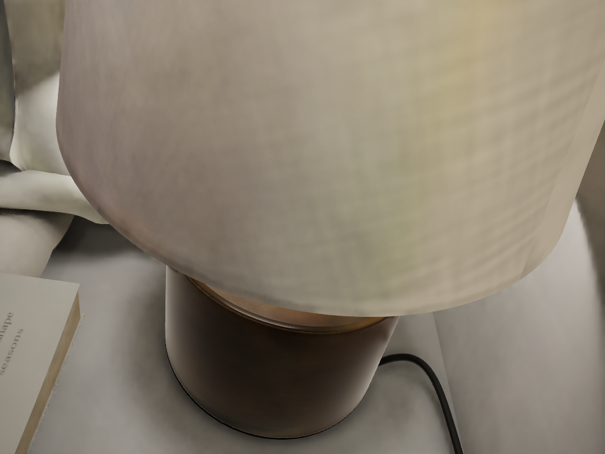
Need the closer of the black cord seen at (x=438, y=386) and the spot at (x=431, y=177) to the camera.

It's the spot at (x=431, y=177).

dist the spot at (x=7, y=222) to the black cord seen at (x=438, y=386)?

The distance is about 308 millimetres.

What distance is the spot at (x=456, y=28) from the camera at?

It's about 135 millimetres away.

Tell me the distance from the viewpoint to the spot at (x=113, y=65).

Looks like 173 millimetres.

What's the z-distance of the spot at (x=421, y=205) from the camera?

Roughly 166 millimetres.

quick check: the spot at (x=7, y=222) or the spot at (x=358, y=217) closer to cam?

I'd say the spot at (x=358, y=217).

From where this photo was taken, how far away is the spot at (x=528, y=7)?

Roughly 136 millimetres.

